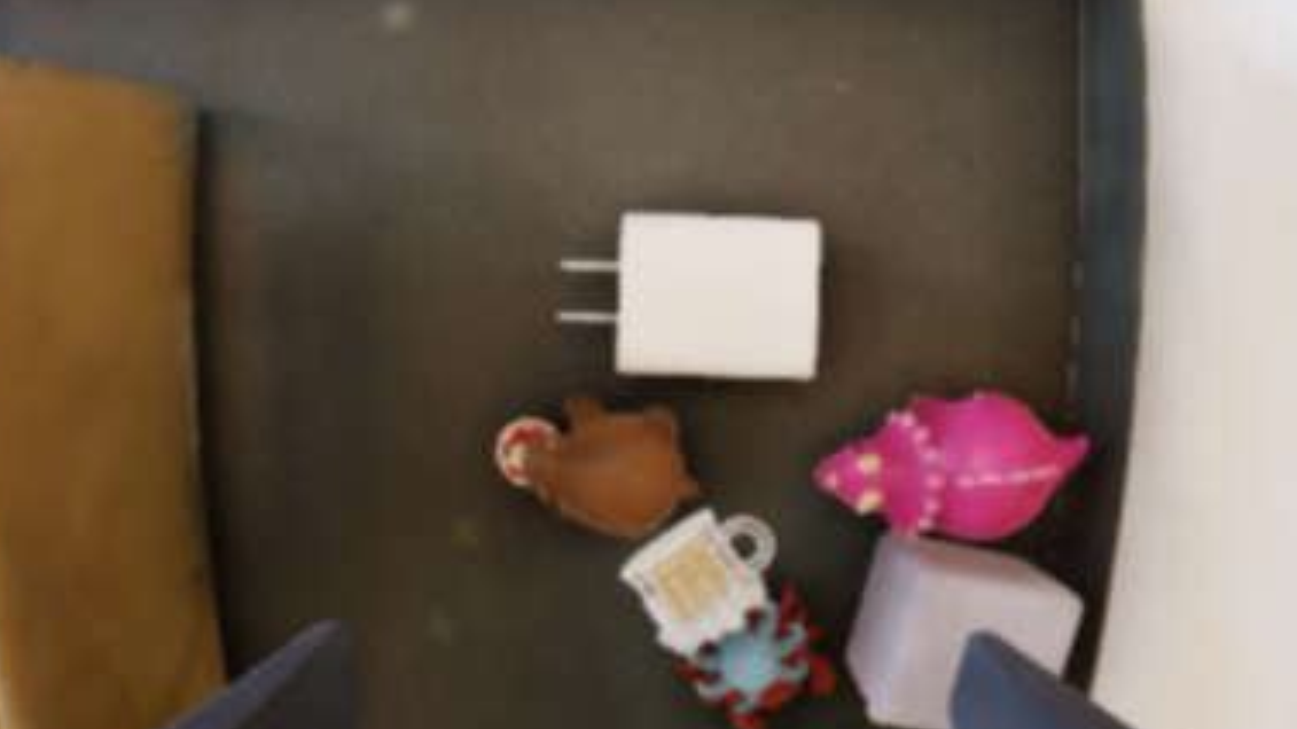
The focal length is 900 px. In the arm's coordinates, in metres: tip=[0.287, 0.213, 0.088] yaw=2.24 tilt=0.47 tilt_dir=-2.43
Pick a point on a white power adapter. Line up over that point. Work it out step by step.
White power adapter: at (665, 290)
Spot straight below the gripper: (666, 537)
Error right in the image ~ -0.001 m
Error up in the image ~ 0.057 m
Image right, in the arm's axes = (cos(yaw), sin(yaw)) = (cos(2.24), sin(2.24)) = (-0.620, 0.784)
Image up, in the arm's axes = (-sin(yaw), cos(yaw)) = (-0.784, -0.620)
Move = error right * image right + error up * image up = -0.001 * (-0.620, 0.784) + 0.057 * (-0.784, -0.620) = (-0.044, -0.036) m
New position = tip + move = (0.287, 0.213) + (-0.044, -0.036) = (0.243, 0.177) m
Length of the move = sqrt((-0.044)**2 + (-0.036)**2) = 0.057 m
Lined up to begin with (within 0.02 m)? 0.057 >= 0.02, so no
